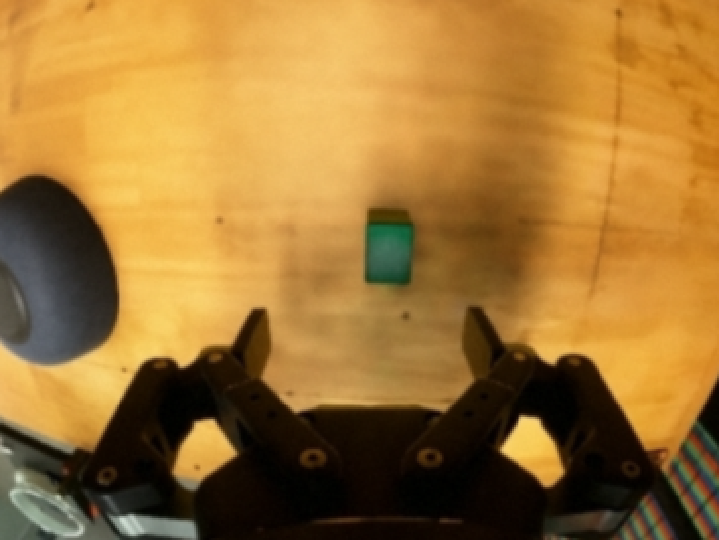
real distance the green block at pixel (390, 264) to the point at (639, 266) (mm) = 204
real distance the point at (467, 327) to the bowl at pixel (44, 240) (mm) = 275
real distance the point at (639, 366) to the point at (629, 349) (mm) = 29
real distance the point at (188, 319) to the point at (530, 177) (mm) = 267
